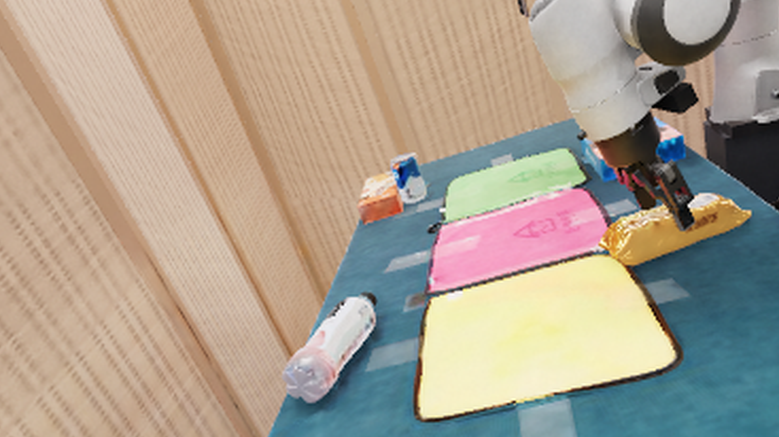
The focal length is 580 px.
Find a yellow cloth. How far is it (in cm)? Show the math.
Position in the image: (508, 351)
Edges: (424, 361), (649, 306)
Apparent size = √((649 - 424)² + (361 - 306)²) = 232 px
True size ≈ 28.2 cm
Depth = focal length · true size / apparent size = 580 · 28.2 / 232 = 70.5 cm
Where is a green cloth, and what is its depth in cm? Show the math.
Position in the image: (525, 170)
Edges: (418, 206), (574, 160)
Apparent size = √((574 - 418)² + (206 - 160)²) = 163 px
True size ≈ 35.5 cm
Depth = focal length · true size / apparent size = 580 · 35.5 / 163 = 126.3 cm
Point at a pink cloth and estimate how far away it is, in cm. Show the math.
Position in the image: (542, 219)
Edges: (433, 257), (602, 214)
Apparent size = √((602 - 433)² + (257 - 214)²) = 174 px
True size ≈ 29.7 cm
Depth = focal length · true size / apparent size = 580 · 29.7 / 174 = 99.0 cm
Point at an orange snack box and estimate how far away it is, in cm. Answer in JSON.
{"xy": [385, 194], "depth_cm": 133.0}
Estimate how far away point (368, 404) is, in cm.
70.8
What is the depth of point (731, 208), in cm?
78.5
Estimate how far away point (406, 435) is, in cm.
63.4
